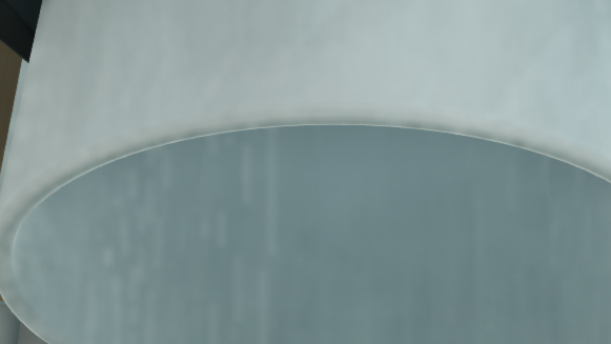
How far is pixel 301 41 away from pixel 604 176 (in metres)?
0.032

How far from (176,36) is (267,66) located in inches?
0.44

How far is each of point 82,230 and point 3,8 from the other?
3.2 centimetres

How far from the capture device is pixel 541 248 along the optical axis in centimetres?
17.2

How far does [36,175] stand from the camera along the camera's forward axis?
119 millimetres

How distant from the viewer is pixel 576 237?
0.167 meters

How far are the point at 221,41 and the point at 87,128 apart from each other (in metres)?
0.016

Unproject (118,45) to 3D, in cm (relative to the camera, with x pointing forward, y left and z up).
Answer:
(11.9, 1.9, 1.3)

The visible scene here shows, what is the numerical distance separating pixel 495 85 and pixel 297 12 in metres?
0.020

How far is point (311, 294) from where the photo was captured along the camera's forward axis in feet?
0.601

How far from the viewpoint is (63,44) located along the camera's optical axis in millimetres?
128

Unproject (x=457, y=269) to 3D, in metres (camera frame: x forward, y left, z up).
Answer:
(0.180, -0.023, -0.015)

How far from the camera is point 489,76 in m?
0.110

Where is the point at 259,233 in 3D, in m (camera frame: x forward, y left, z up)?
(0.186, 0.007, -0.010)

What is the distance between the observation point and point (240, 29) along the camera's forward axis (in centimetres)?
11.2

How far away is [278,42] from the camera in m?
0.111

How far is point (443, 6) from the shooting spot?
11.3 cm

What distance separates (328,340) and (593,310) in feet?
0.135
